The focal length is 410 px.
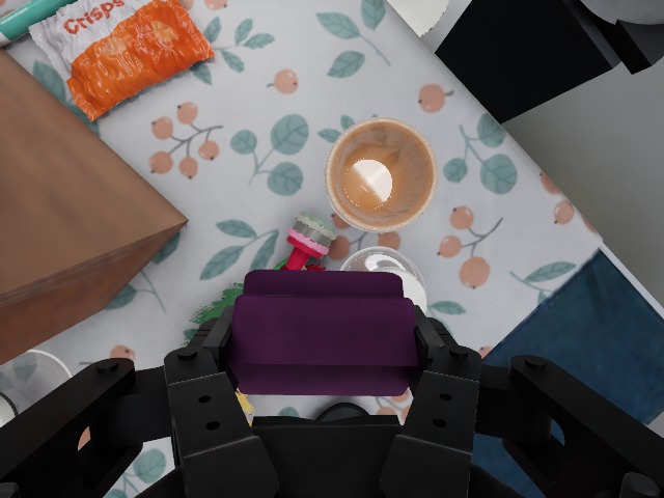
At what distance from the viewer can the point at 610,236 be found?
1103 millimetres

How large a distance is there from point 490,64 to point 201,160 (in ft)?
1.227

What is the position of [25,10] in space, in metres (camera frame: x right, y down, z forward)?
(-0.243, -0.189, 0.322)

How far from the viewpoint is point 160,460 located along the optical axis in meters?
0.374

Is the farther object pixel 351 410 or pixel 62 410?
pixel 351 410

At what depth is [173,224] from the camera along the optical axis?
324mm

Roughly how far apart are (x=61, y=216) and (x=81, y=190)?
41 mm

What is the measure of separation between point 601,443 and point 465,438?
30 millimetres

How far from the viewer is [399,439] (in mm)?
67

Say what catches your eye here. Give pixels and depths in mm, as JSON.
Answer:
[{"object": "amber clear cup", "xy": [371, 165], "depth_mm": 339}, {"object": "purple toy brick", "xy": [291, 316], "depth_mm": 130}, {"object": "colourful feather toy", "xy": [310, 240], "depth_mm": 322}]

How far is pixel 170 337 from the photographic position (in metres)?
0.364

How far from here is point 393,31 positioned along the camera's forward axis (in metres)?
0.346

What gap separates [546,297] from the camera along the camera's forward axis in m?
0.371

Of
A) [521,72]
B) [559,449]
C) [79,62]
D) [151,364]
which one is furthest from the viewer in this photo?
[521,72]

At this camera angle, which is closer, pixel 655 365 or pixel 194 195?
pixel 194 195

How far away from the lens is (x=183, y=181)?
1.157ft

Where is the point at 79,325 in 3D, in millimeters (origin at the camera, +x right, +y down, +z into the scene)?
(-225, 68, 361)

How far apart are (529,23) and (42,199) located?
44.1 cm
